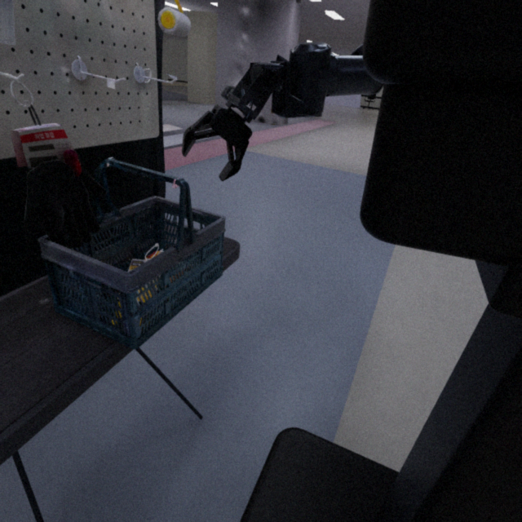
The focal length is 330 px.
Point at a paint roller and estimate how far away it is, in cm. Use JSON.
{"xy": [169, 20], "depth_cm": 63.5}
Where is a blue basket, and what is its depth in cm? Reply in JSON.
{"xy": [134, 280], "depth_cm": 50.7}
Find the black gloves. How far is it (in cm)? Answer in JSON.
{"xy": [62, 192], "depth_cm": 51.3}
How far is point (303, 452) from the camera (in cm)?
96.1
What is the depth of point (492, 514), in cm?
41.4
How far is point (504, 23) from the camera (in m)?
0.20
